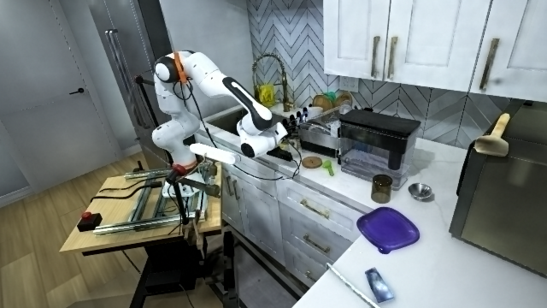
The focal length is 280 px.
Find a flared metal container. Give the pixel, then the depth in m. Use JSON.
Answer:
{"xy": [421, 191], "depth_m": 1.062}

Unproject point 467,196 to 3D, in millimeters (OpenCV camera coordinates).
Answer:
(542, 118, 783)

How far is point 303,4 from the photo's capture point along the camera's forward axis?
163.9 cm

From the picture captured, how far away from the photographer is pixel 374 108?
1.58 metres

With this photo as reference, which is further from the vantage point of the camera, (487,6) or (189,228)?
(189,228)

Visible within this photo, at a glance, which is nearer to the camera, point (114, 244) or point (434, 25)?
point (434, 25)

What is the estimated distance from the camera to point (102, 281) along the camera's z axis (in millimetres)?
2003

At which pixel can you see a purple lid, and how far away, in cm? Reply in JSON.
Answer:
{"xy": [379, 229], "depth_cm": 93.5}

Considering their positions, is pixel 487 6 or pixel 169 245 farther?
pixel 169 245

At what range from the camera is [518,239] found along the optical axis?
0.73 metres

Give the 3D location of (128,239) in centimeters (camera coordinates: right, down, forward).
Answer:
(-66.1, 38.8, 127.5)

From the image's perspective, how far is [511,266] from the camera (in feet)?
2.55

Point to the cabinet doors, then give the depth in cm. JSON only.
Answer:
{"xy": [258, 201], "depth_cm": 170.1}

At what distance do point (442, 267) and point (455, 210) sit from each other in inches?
6.59

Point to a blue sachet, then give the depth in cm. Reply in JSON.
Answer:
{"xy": [375, 286], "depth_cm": 74.7}

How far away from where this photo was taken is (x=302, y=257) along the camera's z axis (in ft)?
5.14

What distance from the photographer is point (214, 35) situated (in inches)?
74.04

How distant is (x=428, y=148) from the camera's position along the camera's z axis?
136.0 cm

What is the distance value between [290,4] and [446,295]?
5.414ft

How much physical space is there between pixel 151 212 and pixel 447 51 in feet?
4.77

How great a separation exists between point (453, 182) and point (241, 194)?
3.852ft
